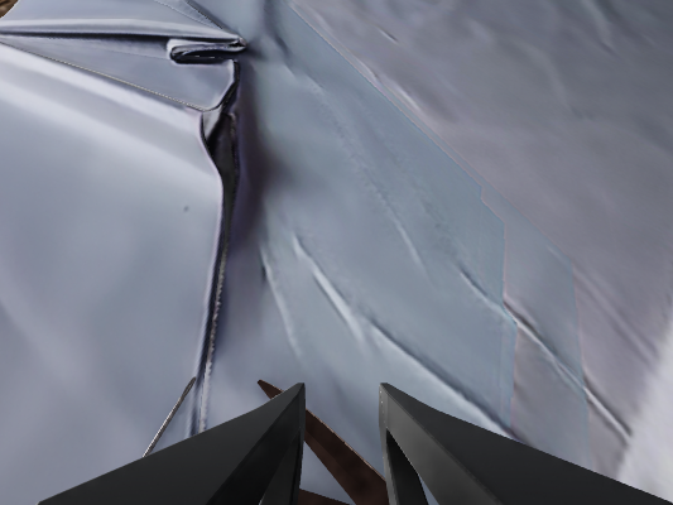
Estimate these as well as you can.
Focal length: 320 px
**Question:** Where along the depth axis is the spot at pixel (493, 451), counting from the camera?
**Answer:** 0.046 m.

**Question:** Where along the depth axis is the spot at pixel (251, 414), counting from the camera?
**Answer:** 0.064 m.

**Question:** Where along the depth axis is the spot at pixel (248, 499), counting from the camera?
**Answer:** 0.044 m.

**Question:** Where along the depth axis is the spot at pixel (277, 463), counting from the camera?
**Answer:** 0.060 m.

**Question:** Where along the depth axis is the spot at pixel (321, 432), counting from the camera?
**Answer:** 0.184 m.

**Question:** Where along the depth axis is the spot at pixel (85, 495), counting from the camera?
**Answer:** 0.034 m.

